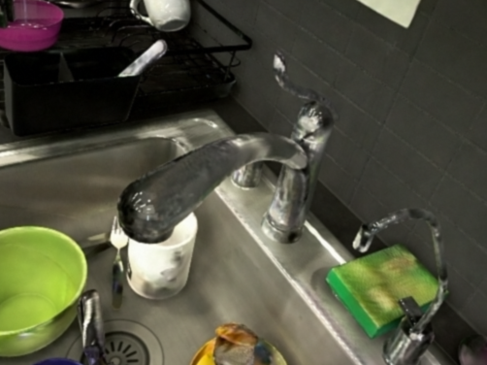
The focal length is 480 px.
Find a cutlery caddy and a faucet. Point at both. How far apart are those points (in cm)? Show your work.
Cutlery caddy: at (84, 83), depth ≈ 56.0 cm
Faucet: at (306, 149), depth ≈ 52.4 cm
Gap across the image ≈ 26.8 cm
Depth gap = 56.0 − 52.4 = 3.6 cm
Distance = √(gap across the image² + depth gap²) = √(26.8² + 3.6²) = 27.0 cm
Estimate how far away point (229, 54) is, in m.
0.851
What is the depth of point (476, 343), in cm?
52.8
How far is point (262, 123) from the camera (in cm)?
81.1
